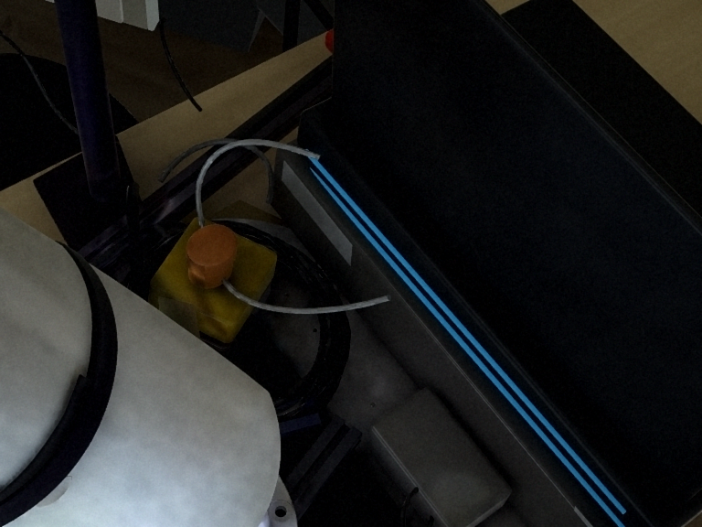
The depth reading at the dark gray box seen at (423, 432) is 85 cm.
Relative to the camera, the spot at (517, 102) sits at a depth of 64 cm.
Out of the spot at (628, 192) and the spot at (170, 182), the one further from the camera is the spot at (170, 182).
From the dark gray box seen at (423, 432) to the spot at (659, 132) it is 32 cm.
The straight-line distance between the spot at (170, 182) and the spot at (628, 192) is 47 cm.
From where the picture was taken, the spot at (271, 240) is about 92 cm away.
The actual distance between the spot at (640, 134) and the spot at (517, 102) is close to 31 cm.
